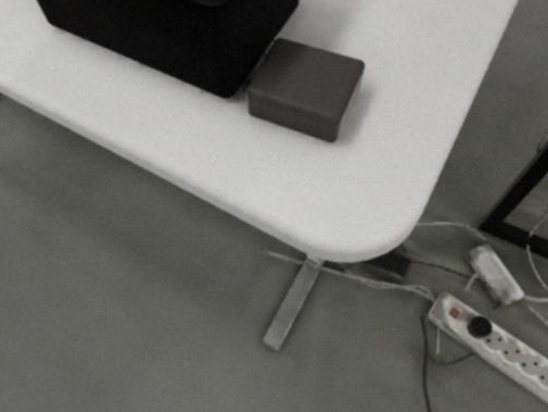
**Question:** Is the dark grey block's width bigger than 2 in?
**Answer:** yes

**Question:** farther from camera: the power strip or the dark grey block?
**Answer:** the power strip

